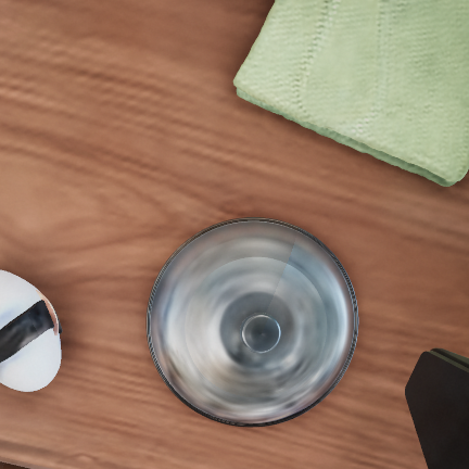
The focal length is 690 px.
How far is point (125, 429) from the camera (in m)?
0.31
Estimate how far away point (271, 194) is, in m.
0.30
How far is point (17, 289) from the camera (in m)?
0.28
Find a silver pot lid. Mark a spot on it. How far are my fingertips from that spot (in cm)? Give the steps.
Where the fingertips would meet: pixel (200, 367), depth: about 10.8 cm
Silver pot lid: pixel (289, 307), depth: about 28.8 cm
Ahead = object depth - fingertip depth = 28.8 - 10.8 = 18.0 cm
Right of the fingertips: about 5.3 cm
Down from the fingertips: about 1.0 cm
Total distance = sqrt(ahead^2 + right^2 + down^2) = sqrt(18.0^2 + 5.3^2 + 1.0^2) = 18.8 cm
